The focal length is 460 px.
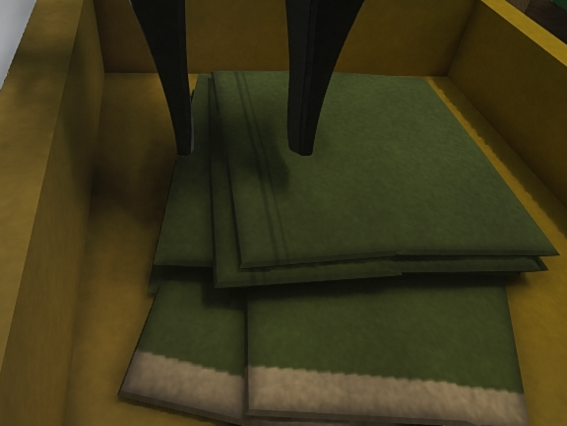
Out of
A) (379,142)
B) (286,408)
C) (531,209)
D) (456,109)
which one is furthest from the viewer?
(456,109)

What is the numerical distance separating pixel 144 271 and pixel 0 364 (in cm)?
9.7

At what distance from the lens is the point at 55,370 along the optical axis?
14.3cm

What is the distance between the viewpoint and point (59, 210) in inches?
6.36

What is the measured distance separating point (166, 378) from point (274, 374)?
0.04 meters

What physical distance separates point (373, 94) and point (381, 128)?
0.123 ft

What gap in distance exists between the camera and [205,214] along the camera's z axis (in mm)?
203

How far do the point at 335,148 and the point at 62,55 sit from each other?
0.13 meters

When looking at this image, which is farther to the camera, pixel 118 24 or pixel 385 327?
pixel 118 24

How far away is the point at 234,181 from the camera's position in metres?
0.21

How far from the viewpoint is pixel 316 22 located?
16.8 cm

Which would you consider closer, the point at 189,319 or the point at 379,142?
the point at 189,319

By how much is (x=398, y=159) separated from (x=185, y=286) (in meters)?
0.12

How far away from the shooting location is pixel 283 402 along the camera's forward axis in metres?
0.15

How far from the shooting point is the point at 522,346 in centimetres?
19.4

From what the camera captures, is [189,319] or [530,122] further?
[530,122]

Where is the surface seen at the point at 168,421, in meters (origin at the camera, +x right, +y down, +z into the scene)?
(-0.039, 0.070, 0.155)

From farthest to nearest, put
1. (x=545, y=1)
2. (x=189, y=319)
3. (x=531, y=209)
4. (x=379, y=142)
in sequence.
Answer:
1. (x=545, y=1)
2. (x=531, y=209)
3. (x=379, y=142)
4. (x=189, y=319)

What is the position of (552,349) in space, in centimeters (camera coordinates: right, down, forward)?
(11.4, 5.8, 19.5)

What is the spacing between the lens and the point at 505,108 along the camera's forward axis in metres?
0.31

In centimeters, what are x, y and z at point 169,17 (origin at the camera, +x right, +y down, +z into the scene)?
(-3.8, -6.6, 15.6)

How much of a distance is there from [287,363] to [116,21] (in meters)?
0.24

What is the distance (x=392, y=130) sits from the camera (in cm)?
25.3
